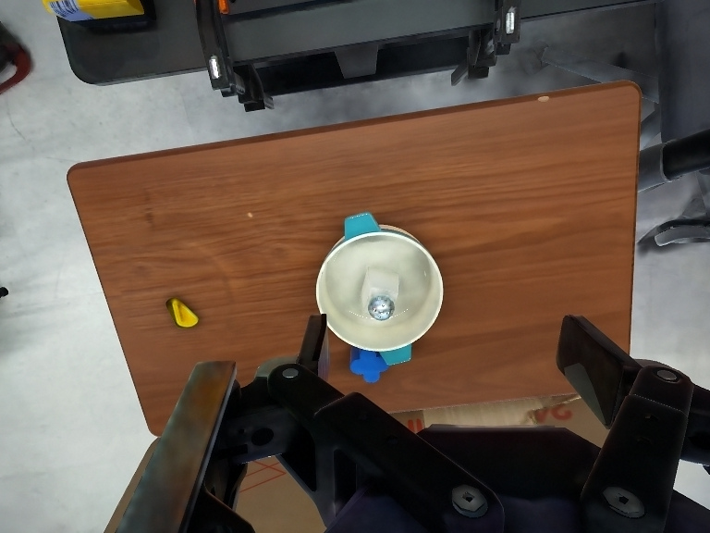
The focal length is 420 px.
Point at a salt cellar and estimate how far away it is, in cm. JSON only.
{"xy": [375, 299], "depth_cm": 39.7}
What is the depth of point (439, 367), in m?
0.500
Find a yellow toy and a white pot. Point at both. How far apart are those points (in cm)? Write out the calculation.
Yellow toy: at (177, 309), depth ≈ 47.7 cm
White pot: at (363, 331), depth ≈ 45.9 cm
Offset across the image ≈ 21.3 cm
Depth offset = 47.7 - 45.9 = 1.8 cm
Straight-line distance = sqrt(offset across the image^2 + depth offset^2) = sqrt(21.3^2 + 1.8^2) = 21.4 cm
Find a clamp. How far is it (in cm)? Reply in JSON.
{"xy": [209, 35], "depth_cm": 36.8}
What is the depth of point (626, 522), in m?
0.066
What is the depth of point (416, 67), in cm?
104.4
